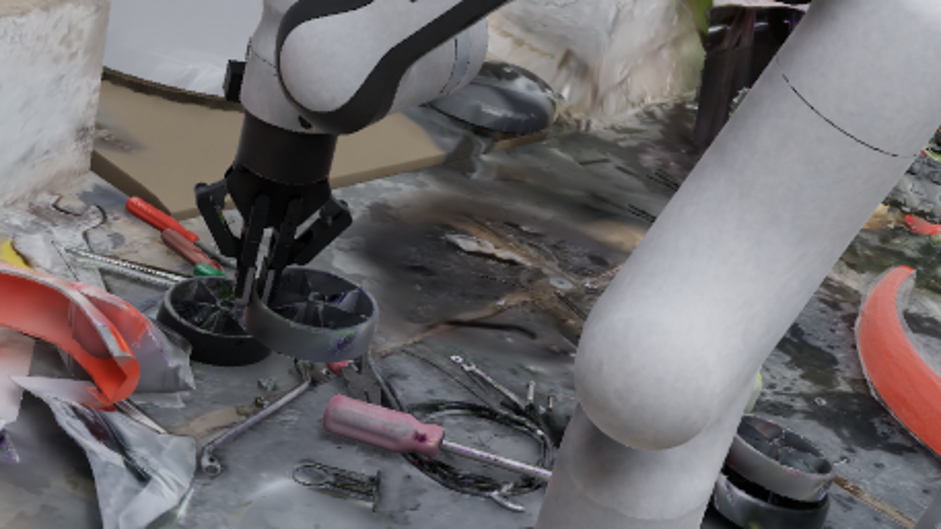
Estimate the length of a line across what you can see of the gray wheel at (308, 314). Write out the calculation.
True size ≈ 10.3 cm
Edges: (251, 300), (375, 331)
Apparent size = sqrt((375 - 251)^2 + (331 - 300)^2) = 128 px
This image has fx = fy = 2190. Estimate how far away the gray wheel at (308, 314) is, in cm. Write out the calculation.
Distance = focal length * true size / apparent size = 2190 * 10.3 / 128 = 176.2 cm
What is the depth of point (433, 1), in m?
1.473
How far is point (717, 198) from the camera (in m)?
1.388
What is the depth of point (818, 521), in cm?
194.8
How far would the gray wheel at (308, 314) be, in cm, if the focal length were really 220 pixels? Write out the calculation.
Distance = focal length * true size / apparent size = 220 * 10.3 / 128 = 17.7 cm
